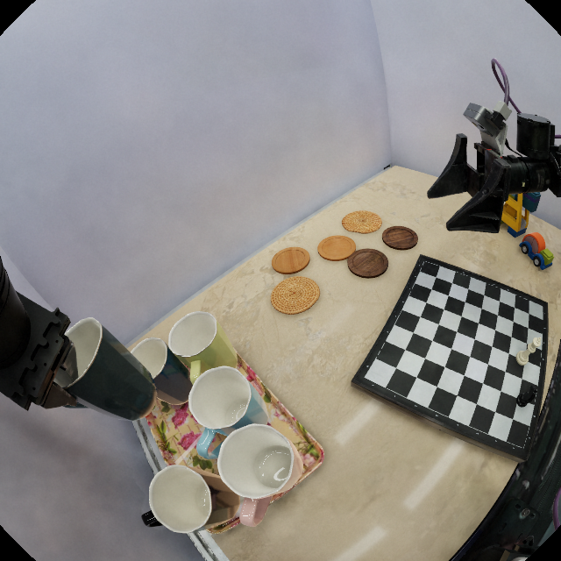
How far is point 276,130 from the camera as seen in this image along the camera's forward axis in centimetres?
55.5

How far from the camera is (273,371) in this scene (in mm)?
413

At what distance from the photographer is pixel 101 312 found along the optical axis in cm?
48.0

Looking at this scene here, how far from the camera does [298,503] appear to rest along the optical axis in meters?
0.252

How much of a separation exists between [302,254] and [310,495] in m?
0.489

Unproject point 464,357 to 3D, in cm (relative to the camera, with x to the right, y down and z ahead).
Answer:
(28.7, 12.0, 31.7)

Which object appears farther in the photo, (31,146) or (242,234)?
(242,234)

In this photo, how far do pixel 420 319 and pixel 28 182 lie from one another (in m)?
0.736

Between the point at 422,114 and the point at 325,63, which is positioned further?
the point at 422,114

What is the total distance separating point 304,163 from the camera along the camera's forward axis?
0.657 meters

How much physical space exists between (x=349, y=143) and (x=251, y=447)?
832mm

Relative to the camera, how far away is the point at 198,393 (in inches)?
11.74

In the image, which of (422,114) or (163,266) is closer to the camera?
(163,266)

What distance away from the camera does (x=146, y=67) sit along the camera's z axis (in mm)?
313

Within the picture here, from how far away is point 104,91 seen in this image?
0.291 m

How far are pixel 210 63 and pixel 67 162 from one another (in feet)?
1.118

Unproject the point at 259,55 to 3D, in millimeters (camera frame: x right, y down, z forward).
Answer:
(-49, -510, 423)
